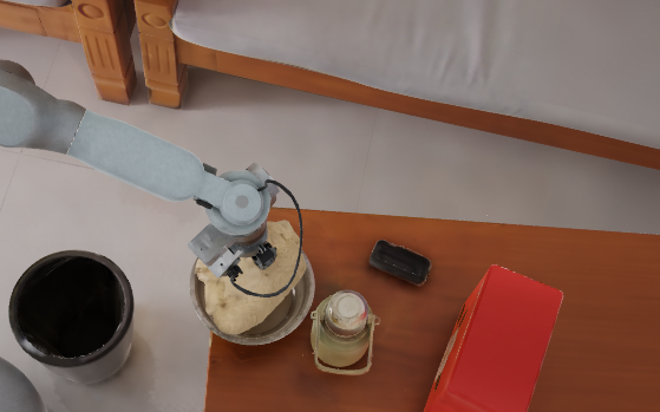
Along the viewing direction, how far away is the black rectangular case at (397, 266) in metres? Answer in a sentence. The estimated depth of the black rectangular case at (397, 266) from the camera is 1.97 m.
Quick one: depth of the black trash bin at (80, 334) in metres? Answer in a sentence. The black trash bin at (80, 334) appears at a camera distance of 2.34 m.
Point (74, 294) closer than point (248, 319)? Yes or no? No.
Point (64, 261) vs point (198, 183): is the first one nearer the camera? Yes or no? No.
